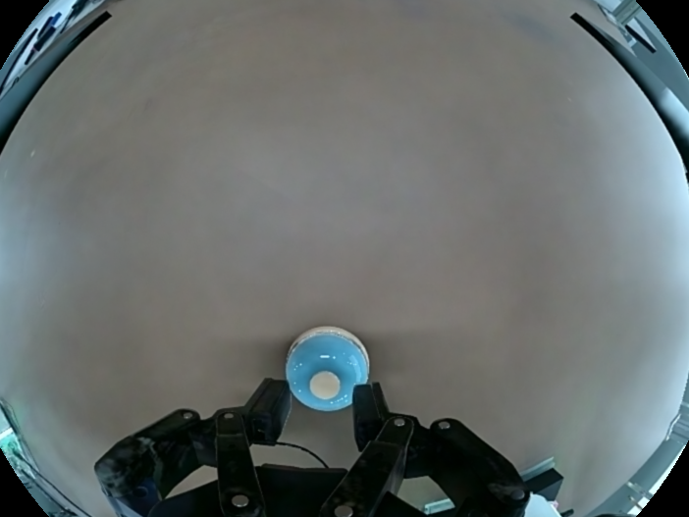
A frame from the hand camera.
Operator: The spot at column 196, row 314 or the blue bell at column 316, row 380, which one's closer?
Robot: That's the blue bell at column 316, row 380.
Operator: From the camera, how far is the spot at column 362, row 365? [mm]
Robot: 178 mm or so.
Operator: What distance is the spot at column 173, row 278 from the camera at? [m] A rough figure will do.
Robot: The camera is 0.21 m from the spot at column 173, row 278.
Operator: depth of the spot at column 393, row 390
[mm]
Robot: 202 mm, roughly.
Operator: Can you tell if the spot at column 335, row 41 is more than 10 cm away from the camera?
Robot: yes
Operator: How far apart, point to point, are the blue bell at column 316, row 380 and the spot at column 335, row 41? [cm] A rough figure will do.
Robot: That's roughly 31 cm.
